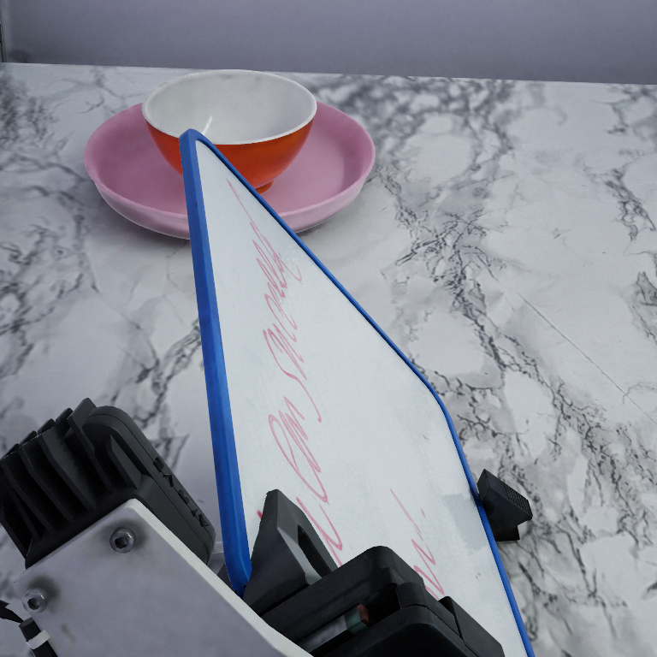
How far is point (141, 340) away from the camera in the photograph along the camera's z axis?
78.8cm

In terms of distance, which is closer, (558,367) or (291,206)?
(558,367)

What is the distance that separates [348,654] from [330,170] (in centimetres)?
66.8

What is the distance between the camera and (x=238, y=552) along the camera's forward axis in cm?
36.8

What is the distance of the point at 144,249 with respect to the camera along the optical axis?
87.4 cm

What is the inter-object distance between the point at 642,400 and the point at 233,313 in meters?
0.334

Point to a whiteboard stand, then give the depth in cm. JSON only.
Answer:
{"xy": [503, 498], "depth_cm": 63.0}

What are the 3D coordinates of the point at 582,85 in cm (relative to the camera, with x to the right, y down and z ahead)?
(20.7, -19.9, 110.3)

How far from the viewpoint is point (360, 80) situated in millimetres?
1102

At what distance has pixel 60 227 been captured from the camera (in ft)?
2.940

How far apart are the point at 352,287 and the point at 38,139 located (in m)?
0.305

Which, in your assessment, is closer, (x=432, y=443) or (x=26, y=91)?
(x=432, y=443)

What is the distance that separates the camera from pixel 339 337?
598mm

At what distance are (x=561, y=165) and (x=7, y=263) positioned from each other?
15.82 inches

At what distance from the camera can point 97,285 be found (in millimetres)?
837

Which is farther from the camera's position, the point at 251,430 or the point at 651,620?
the point at 651,620

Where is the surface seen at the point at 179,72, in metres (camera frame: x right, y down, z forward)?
(-0.123, -0.211, 1.111)

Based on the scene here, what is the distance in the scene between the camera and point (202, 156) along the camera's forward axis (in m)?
0.583
